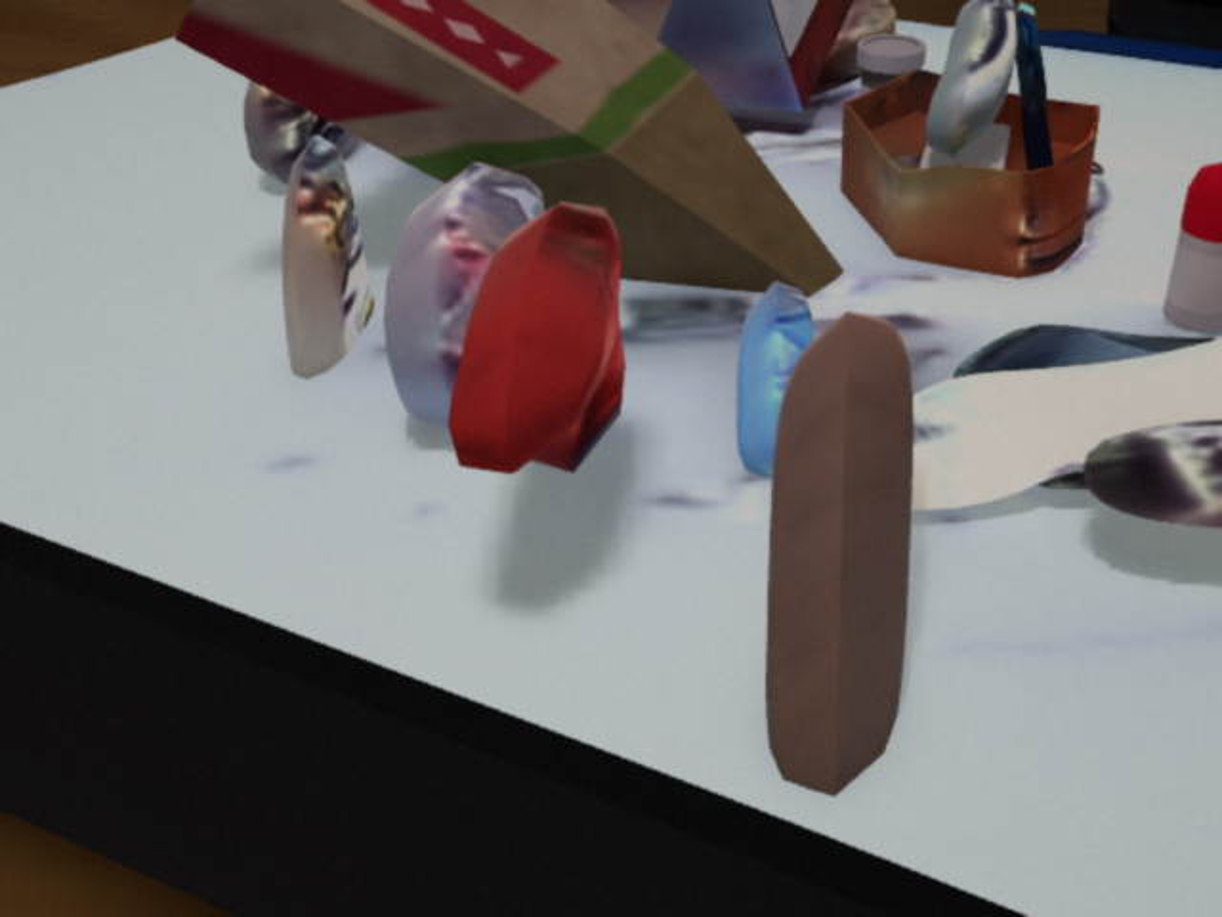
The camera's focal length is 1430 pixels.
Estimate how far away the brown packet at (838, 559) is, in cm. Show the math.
True size ~ 17.8 cm
Opposite edges: (829, 794), (848, 311)
Size in the image = sqrt((848 - 829)**2 + (794 - 311)**2) = 483 px
Distance from the camera = focal length * true size / size in the image = 1430 * 17.8 / 483 = 52.7 cm
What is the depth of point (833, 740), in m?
0.469
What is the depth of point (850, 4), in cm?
113.2
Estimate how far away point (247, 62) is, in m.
0.725
